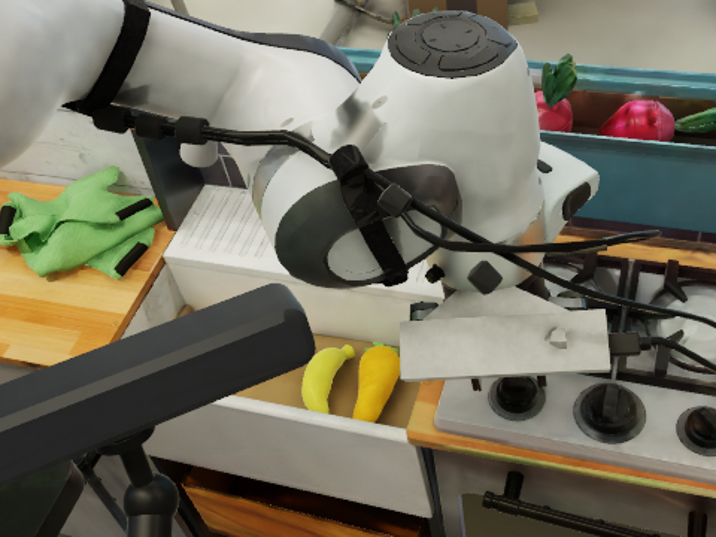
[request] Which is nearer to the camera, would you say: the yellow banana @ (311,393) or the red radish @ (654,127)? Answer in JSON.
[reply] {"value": "red radish"}
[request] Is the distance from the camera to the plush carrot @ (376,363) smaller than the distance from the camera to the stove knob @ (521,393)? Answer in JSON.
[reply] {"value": false}
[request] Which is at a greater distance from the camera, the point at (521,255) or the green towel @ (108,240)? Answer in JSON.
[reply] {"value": "green towel @ (108,240)"}
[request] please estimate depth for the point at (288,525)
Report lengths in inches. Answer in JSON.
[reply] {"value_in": 41.1}
